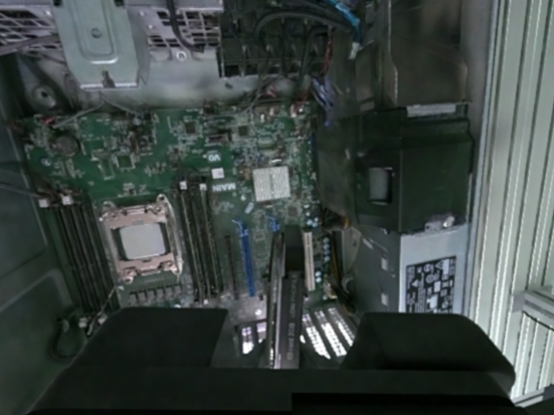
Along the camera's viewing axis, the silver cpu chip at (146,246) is 313 millimeters out.
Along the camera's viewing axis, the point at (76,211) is 295 millimeters out.
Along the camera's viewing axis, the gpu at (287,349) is 115 millimeters out.
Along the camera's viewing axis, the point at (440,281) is 231 millimeters out.
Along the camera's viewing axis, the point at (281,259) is 123 millimeters out.
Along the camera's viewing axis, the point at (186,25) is 236 millimeters out.
